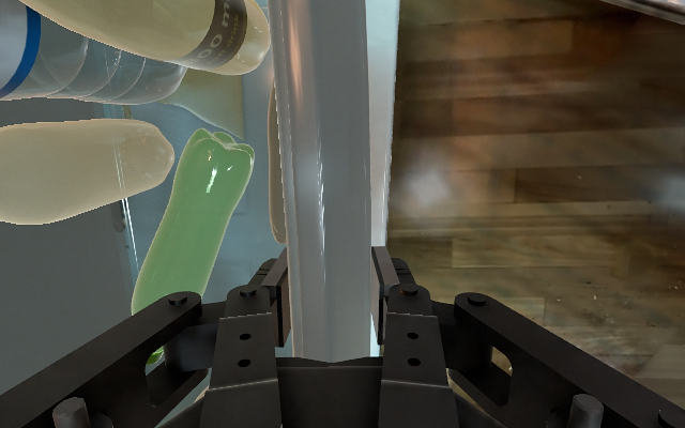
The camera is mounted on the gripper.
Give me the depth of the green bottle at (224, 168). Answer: 295 millimeters.
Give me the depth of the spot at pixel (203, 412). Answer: 60 millimeters.
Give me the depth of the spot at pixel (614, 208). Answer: 437 millimeters.
